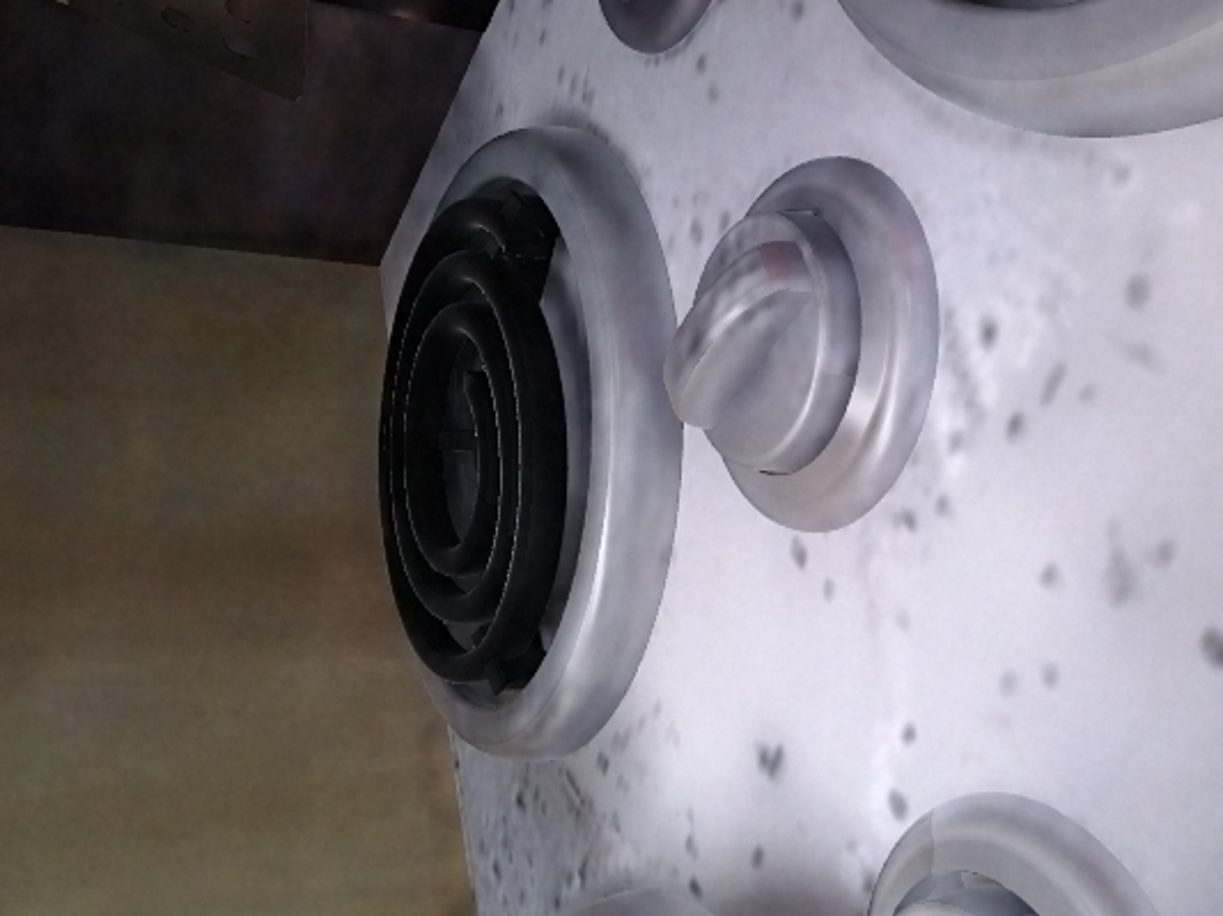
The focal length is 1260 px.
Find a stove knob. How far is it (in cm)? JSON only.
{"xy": [783, 359], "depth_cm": 17.2}
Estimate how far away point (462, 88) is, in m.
0.32
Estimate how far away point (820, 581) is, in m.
0.18
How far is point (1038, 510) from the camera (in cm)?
14.8
